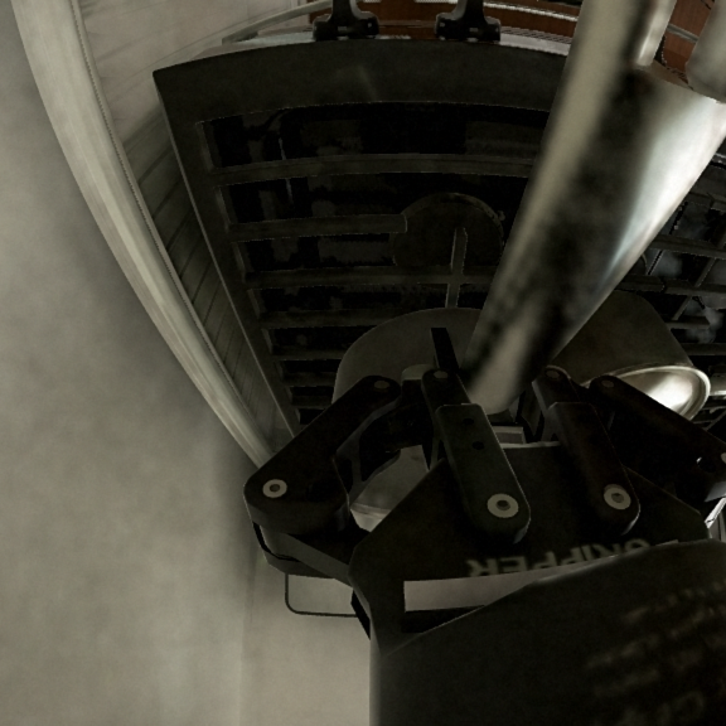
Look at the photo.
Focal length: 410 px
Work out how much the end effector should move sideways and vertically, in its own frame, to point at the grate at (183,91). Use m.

0.157 m left / 0.133 m up

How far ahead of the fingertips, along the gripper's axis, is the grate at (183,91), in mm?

~85 mm

